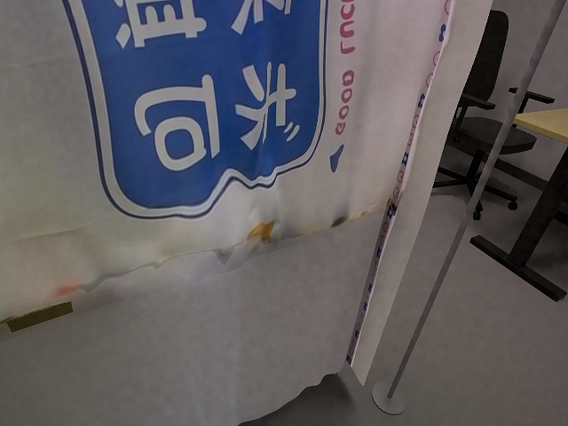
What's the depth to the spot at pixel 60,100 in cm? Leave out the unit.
42.2

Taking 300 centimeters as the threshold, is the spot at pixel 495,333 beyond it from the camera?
No.

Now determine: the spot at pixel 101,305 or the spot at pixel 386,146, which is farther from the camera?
spot at pixel 386,146

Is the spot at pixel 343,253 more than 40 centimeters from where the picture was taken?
Yes.

